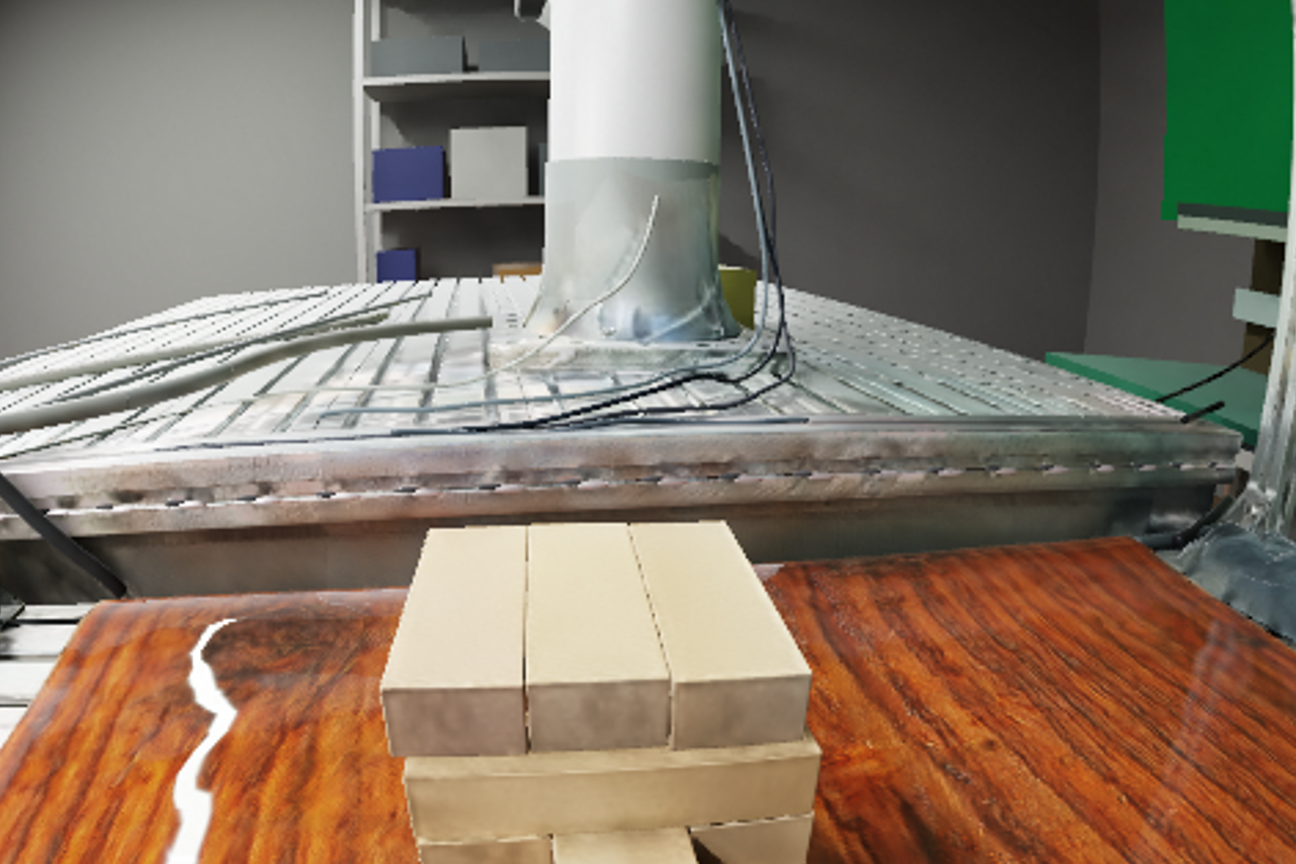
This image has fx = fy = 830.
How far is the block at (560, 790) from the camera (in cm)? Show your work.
Physical size ≈ 7.4 cm
Edges: (407, 803), (819, 769)
Apparent size = sqrt((819 - 407)^2 + (803 - 769)^2) = 413 px
Depth = focal length * physical size / apparent size = 830 * 7.4 / 413 = 14.9 cm
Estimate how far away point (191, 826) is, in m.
0.237
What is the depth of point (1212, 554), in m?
0.416
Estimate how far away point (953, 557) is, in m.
0.438
